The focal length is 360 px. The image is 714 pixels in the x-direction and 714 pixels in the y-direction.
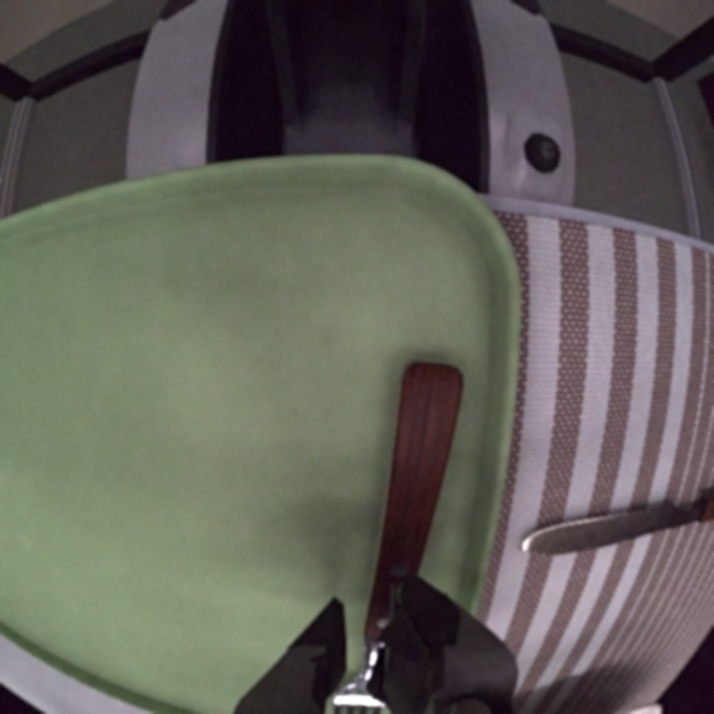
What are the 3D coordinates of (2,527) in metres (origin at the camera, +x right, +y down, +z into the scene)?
(-0.187, 0.090, 0.109)

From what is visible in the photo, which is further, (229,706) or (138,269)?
(229,706)

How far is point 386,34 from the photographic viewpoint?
29.0 cm

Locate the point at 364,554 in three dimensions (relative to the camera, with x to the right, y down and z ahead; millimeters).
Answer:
(2, 63, 104)

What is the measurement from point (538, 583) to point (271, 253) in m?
0.152

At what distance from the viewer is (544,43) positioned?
314 mm

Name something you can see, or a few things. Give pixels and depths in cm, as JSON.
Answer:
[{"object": "table knife", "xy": [586, 533], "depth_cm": 10.4}]

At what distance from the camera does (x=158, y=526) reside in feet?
0.341

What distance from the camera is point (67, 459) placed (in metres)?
0.101

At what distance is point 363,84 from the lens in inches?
14.12

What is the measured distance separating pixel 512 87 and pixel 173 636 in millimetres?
539

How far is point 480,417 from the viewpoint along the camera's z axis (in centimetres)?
9.7

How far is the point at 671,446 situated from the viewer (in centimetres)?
10.4

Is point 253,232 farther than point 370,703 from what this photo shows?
No

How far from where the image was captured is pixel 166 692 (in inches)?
4.79

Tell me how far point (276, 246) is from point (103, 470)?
9.7cm

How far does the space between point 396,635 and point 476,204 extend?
105 mm
